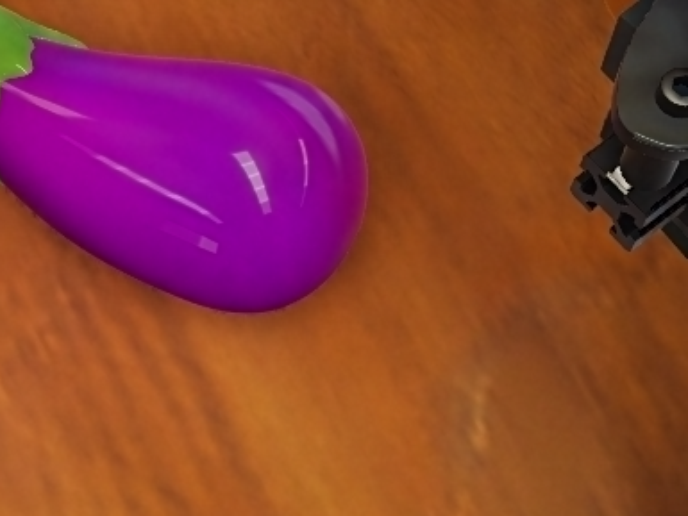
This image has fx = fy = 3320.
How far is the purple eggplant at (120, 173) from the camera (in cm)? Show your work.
Physical size ~ 3.3 cm
Edges: (100, 260), (148, 57)
Apparent size = sqrt((148 - 100)**2 + (260 - 57)**2) = 209 px
Depth = focal length * physical size / apparent size = 3320 * 3.3 / 209 = 52.4 cm
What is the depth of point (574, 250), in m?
0.526
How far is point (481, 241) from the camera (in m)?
0.527
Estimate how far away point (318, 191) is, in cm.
51.1
